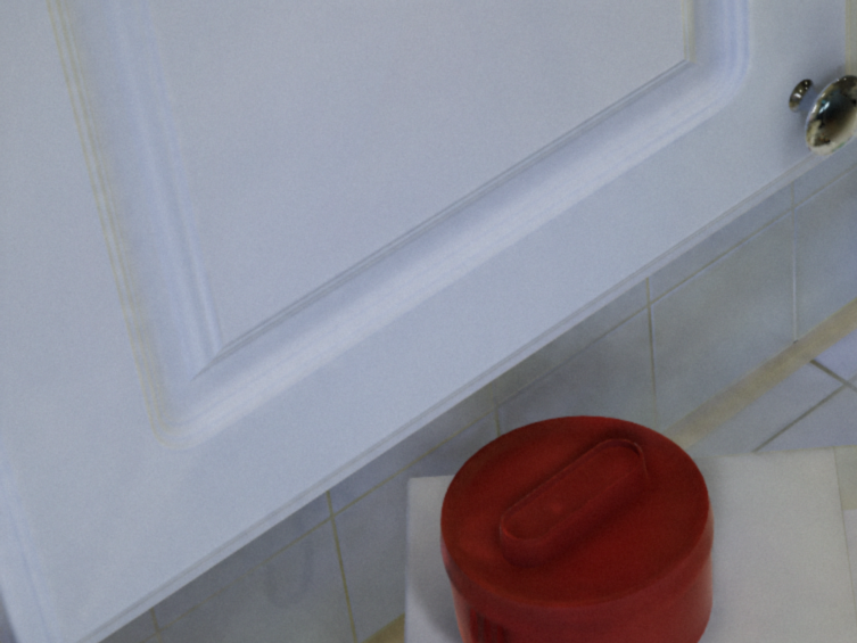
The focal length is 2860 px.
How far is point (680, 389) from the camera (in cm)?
162.3
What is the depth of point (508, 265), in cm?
94.9
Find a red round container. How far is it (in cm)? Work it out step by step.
Position in the image: (541, 511)
Edge pixels: (443, 559), (712, 559)
Span in the image = 712 - 443 = 269 px
True span ≈ 11.6 cm
Distance = focal length · true span / span in the image = 2860 · 11.6 / 269 = 123.3 cm
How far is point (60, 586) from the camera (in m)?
0.879
